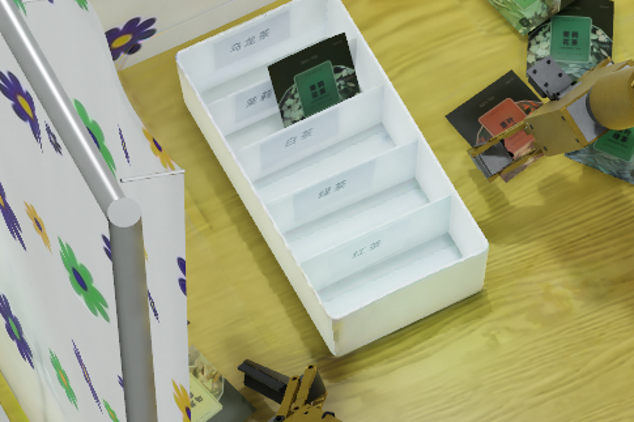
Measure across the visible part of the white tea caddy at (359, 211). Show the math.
Physical size ≈ 32.2 cm
Opposite edges: (247, 21), (422, 318)
Size in pixels = √((422 - 247)² + (318 - 21)²) = 345 px
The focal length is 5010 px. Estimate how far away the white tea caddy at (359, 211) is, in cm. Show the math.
Distance from the camera = focal length · physical size / size in pixels = 5010 · 32.2 / 345 = 467.6 cm
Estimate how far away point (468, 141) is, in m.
4.548
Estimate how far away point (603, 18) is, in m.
4.619
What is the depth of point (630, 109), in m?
4.226
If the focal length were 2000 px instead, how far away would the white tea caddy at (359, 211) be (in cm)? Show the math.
Distance from the camera = focal length · physical size / size in pixels = 2000 · 32.2 / 345 = 186.7 cm
